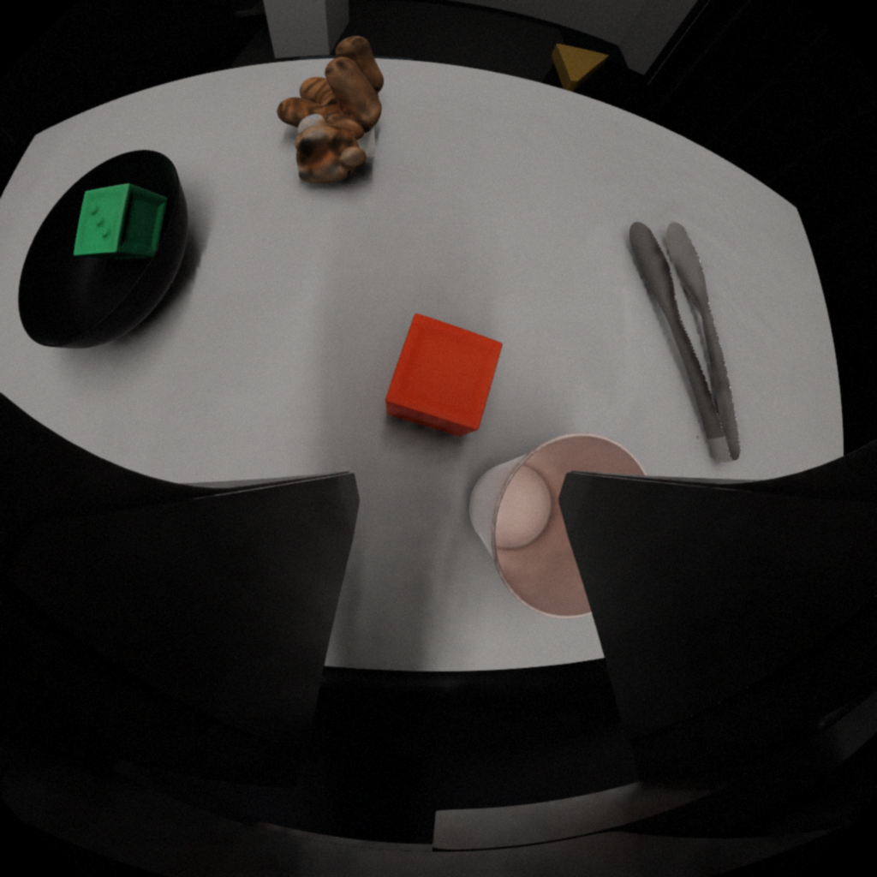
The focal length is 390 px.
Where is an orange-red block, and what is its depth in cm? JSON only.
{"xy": [430, 378], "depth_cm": 21.5}
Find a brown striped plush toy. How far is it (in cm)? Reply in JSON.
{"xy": [349, 102], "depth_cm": 22.0}
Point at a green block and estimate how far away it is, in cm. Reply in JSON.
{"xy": [105, 210], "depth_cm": 18.0}
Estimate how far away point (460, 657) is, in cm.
25.8
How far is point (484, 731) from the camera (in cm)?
24.3
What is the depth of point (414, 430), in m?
0.266
